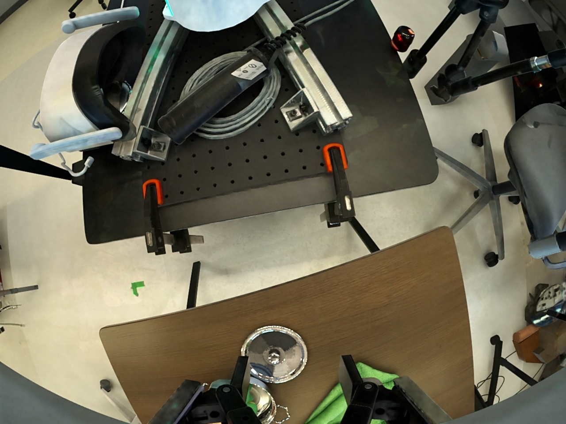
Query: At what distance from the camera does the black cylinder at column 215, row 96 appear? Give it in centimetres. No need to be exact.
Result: 32
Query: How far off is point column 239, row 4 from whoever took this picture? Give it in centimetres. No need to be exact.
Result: 29
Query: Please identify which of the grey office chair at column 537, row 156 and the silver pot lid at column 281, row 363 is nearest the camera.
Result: silver pot lid
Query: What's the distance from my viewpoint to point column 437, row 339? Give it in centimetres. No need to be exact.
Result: 36
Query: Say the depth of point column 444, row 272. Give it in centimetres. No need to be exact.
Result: 37
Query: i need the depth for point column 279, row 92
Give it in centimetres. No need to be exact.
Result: 37
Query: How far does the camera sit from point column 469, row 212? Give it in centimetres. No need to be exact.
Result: 94
